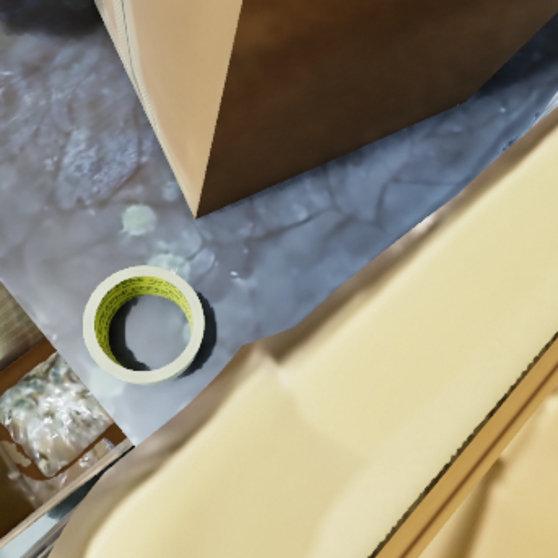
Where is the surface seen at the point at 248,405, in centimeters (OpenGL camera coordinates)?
(-1.5, -5.3, -11.8)

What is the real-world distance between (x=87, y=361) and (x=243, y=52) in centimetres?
24.6

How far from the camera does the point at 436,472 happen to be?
0.11 metres

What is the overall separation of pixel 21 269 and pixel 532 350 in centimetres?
34.9

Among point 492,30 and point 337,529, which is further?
point 492,30

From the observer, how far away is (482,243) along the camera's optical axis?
17.3 centimetres

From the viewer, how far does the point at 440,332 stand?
0.15m

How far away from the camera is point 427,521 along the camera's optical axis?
9.7 centimetres

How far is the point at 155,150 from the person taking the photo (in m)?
0.33

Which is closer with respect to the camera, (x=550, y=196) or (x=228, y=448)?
(x=228, y=448)

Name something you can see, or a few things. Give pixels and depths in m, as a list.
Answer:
- flattened cartons (361,371): 0.134 m
- clear tape roll (95,319): 0.209 m

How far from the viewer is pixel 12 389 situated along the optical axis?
0.73 metres

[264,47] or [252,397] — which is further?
[264,47]

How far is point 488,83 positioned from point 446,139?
0.11 meters

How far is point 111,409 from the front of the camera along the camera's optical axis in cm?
22.6

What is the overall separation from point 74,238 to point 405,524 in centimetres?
31.8

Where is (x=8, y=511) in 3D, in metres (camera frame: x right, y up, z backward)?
(-0.692, -0.600, -0.545)

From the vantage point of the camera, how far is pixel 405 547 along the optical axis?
0.09m
